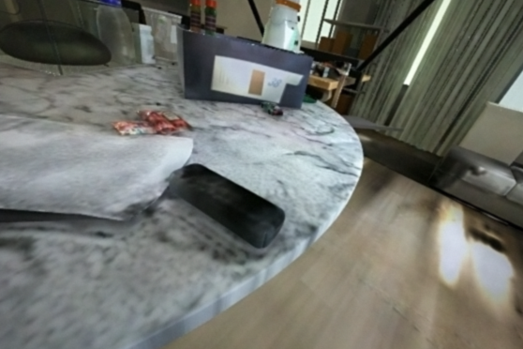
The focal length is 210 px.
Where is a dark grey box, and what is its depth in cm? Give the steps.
Location: (270, 80)
Edges: (178, 60), (305, 90)
Apparent span = sqrt((305 - 178)^2 + (90 - 60)^2) = 130 px
Actual span: about 27.5 cm
Distance = focal length * actual span / apparent span = 210 * 27.5 / 130 = 44.4 cm
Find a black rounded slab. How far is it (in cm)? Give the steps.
Location: (194, 184)
Edges: (214, 219), (237, 183)
Apparent span = sqrt((237 - 214)^2 + (219 - 183)^2) = 43 px
Actual span: about 3.6 cm
Distance = focal length * actual span / apparent span = 210 * 3.6 / 43 = 17.6 cm
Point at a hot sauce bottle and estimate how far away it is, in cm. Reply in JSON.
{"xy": [194, 28], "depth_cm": 53.5}
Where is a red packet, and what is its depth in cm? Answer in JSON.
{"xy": [149, 116], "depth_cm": 28.8}
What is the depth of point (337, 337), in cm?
78.0
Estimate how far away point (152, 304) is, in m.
0.112
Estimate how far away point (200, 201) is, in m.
0.165
